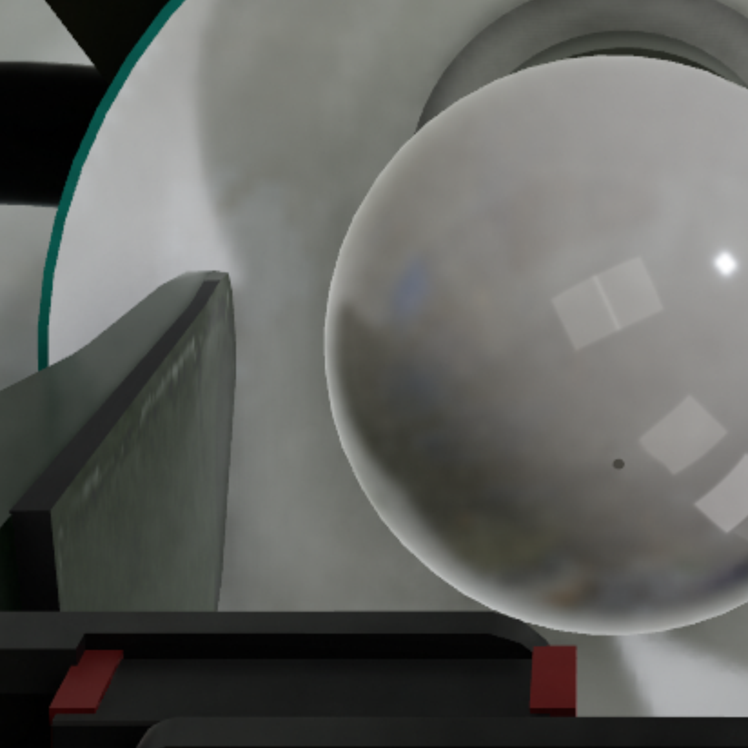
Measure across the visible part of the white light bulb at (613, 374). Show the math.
Actual size ≈ 5.4 cm
Edges: (613, 56), (613, 634)
Size in pixels = 634 - 56 = 578 px
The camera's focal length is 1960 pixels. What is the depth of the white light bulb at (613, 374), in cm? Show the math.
Distance from the camera = focal length × actual size / size in pixels = 1960 × 5.4 / 578 = 18.3 cm
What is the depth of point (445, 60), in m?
0.244
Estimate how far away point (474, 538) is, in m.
0.176
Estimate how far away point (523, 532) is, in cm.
17.3
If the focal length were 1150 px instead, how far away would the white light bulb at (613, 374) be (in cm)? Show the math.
Distance from the camera = focal length × actual size / size in pixels = 1150 × 5.4 / 578 = 10.7 cm
